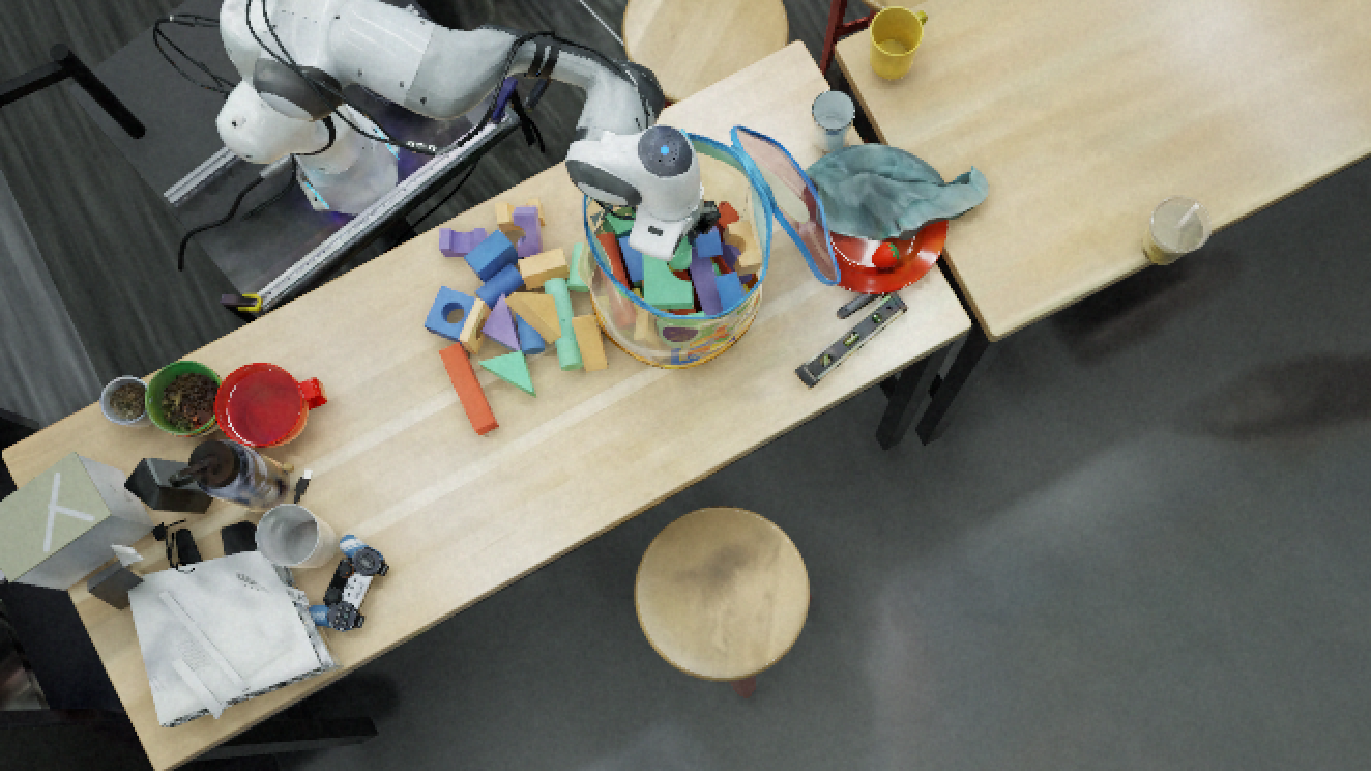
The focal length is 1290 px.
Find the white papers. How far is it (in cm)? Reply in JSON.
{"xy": [185, 635], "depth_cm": 201.8}
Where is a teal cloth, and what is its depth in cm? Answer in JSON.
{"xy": [872, 189], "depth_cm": 217.5}
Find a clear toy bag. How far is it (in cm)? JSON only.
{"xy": [732, 179], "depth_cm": 205.7}
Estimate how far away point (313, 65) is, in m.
1.60
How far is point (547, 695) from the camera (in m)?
3.11
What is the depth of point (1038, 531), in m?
3.18
